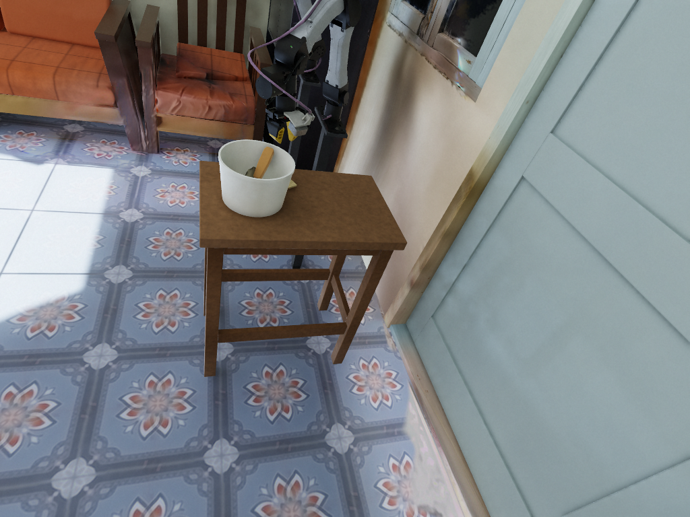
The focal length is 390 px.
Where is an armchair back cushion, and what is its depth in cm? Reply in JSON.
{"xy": [207, 62], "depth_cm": 243.2}
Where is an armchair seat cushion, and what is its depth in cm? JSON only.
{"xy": [194, 95], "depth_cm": 219.7}
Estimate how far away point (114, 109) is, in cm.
211.9
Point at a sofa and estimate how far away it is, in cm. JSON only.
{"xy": [117, 44], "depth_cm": 191.7}
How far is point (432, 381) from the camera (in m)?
1.616
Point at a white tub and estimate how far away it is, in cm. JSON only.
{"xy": [271, 189], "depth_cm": 100.1}
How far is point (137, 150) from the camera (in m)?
2.309
